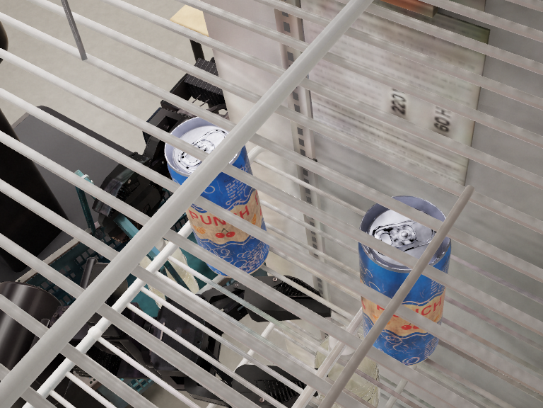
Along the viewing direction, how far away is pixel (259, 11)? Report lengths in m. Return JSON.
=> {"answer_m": 0.514}
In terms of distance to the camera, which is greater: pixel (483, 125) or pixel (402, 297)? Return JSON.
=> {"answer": "pixel (483, 125)"}
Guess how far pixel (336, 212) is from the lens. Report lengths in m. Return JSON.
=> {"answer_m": 0.665}
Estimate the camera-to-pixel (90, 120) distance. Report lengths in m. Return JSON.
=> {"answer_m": 1.947}
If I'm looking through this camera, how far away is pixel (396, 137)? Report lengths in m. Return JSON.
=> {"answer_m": 0.522}
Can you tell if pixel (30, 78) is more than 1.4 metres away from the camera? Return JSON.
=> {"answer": true}
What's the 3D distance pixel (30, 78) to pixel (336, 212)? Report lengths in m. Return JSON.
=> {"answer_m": 1.655}
